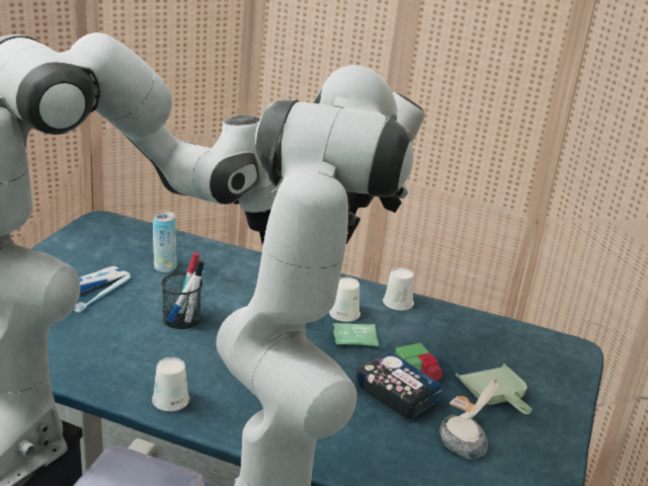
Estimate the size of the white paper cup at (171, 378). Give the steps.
Physical size ≈ 10.2 cm
Opposite edges: (171, 357), (171, 410)
Size in pixels = 410 − 357 = 53 px
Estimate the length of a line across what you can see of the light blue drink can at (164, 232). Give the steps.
Physical size ≈ 15.1 cm
Opposite edges: (164, 210), (165, 272)
Size in pixels = √((165 − 164)² + (272 − 210)²) = 62 px
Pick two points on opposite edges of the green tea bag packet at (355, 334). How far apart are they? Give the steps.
Physical size ≈ 9.6 cm
Opposite edges: (334, 333), (376, 335)
Size in pixels = √((376 − 334)² + (335 − 333)²) = 42 px
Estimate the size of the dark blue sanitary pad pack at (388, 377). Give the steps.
Physical size ≈ 15.4 cm
Opposite edges: (366, 363), (430, 405)
Size in pixels = √((430 − 366)² + (405 − 363)²) = 77 px
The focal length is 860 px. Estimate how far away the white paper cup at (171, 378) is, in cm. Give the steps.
Depth = focal length × physical size / size in pixels = 860 × 10.2 / 53 = 165.5 cm
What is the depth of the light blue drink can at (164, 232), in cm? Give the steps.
Depth = focal length × physical size / size in pixels = 860 × 15.1 / 62 = 209.5 cm
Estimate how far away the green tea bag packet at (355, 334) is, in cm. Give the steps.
Depth = focal length × physical size / size in pixels = 860 × 9.6 / 42 = 196.6 cm
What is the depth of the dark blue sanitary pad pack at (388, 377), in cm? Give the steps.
Depth = focal length × physical size / size in pixels = 860 × 15.4 / 77 = 172.0 cm
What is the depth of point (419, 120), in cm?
160.7
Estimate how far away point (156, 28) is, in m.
2.552
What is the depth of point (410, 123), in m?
1.580
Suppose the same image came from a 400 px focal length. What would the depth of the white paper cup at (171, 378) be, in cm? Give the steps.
Depth = focal length × physical size / size in pixels = 400 × 10.2 / 53 = 77.0 cm
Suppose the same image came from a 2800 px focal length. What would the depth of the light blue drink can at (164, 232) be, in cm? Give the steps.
Depth = focal length × physical size / size in pixels = 2800 × 15.1 / 62 = 681.9 cm
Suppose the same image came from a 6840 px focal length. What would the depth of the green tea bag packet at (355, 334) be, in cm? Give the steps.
Depth = focal length × physical size / size in pixels = 6840 × 9.6 / 42 = 1563.4 cm
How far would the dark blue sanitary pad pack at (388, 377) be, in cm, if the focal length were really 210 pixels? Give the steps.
Depth = focal length × physical size / size in pixels = 210 × 15.4 / 77 = 42.0 cm
